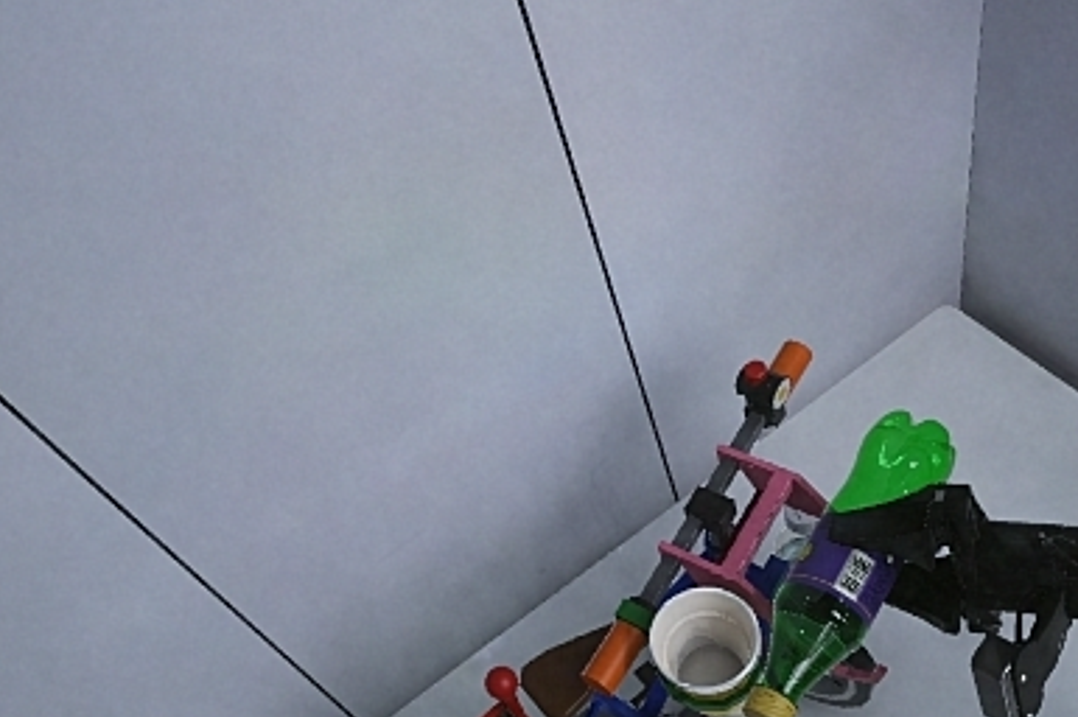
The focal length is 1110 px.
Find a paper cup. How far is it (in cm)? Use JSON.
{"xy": [729, 631], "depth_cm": 79.3}
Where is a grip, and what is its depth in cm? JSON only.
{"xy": [606, 681], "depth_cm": 77.2}
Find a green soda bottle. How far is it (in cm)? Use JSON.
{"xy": [813, 625], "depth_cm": 70.7}
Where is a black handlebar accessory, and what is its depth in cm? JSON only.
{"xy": [757, 376], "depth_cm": 83.5}
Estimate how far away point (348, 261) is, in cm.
75.7
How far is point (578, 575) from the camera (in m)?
1.180
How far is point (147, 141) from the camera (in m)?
0.628
